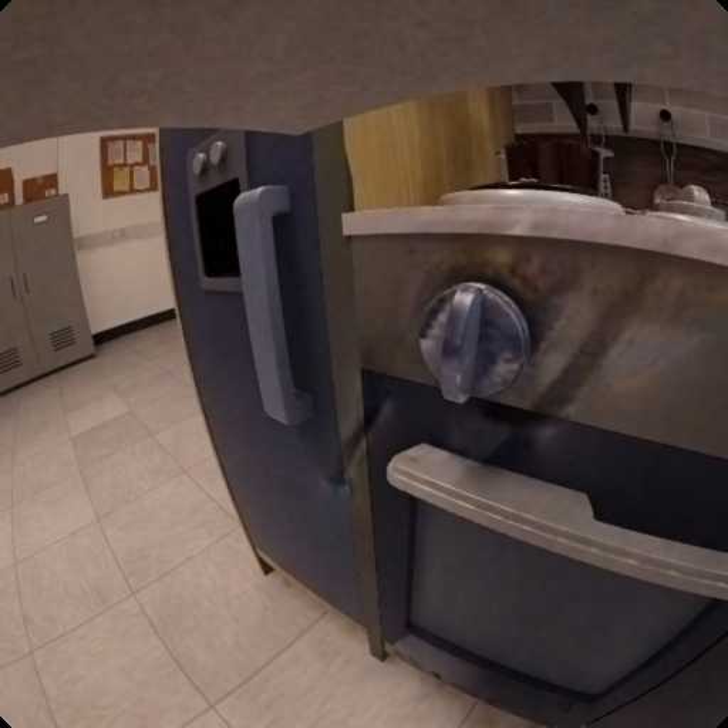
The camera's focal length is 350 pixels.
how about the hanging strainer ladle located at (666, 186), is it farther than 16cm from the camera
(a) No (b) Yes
b
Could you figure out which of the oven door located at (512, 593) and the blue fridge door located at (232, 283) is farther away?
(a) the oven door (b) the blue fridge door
b
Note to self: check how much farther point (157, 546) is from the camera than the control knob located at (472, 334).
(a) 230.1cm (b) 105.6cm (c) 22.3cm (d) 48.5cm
d
